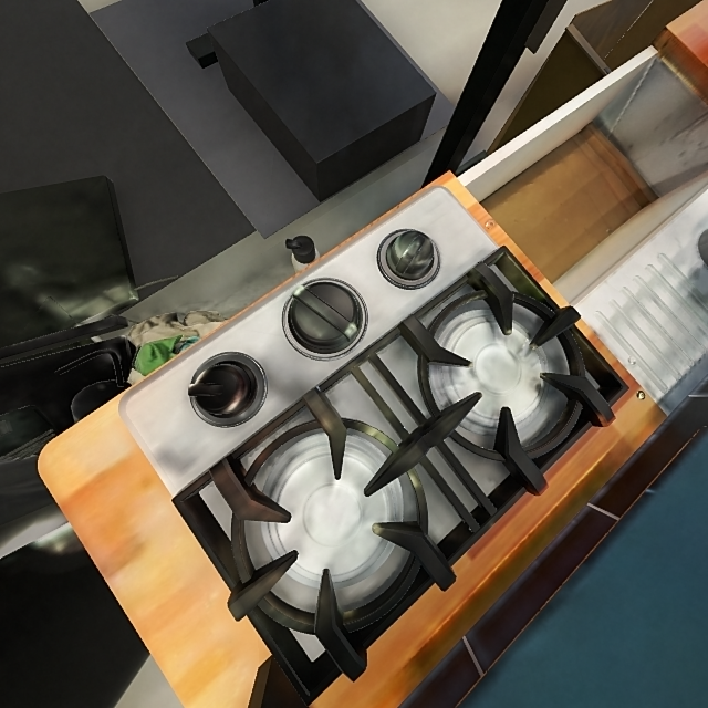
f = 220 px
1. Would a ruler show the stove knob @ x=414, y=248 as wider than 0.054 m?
no
